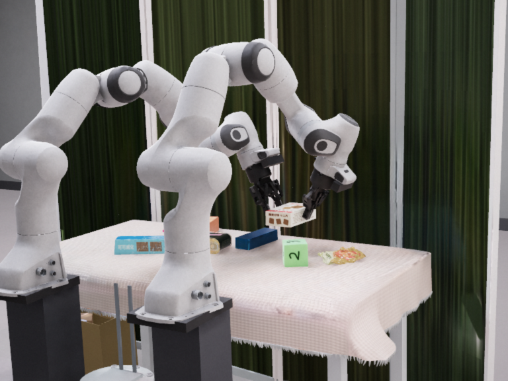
### What would you say the width of the green die is?
[1] 0.22 meters
[2] 0.11 meters
[3] 0.15 meters
[4] 0.07 meters
[4]

### How far away does the green die sit from the point where this was shot?
[1] 0.95 meters
[2] 0.61 meters
[3] 1.49 meters
[4] 2.33 meters
[4]

